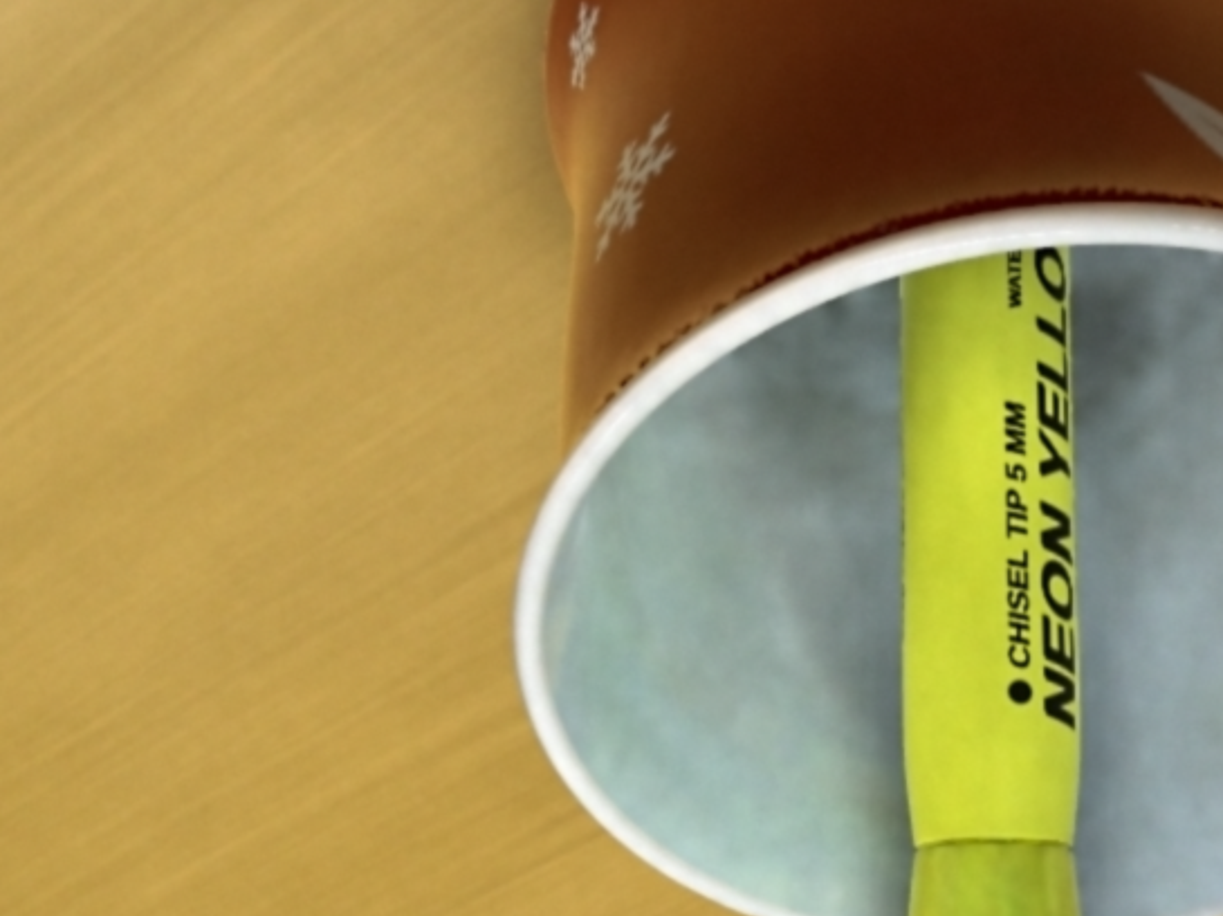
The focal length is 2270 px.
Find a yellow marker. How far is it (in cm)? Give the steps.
Location: (1006, 618)
Edges: (902, 547), (1074, 546)
Size in the image = sqrt((1074 - 902)^2 + (547 - 546)^2) = 172 px
Physical size: about 1.7 cm
Depth = focal length * physical size / size in the image = 2270 * 1.7 / 172 = 22.4 cm
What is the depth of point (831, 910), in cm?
22.7
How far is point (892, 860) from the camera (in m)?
0.232
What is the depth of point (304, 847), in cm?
36.6
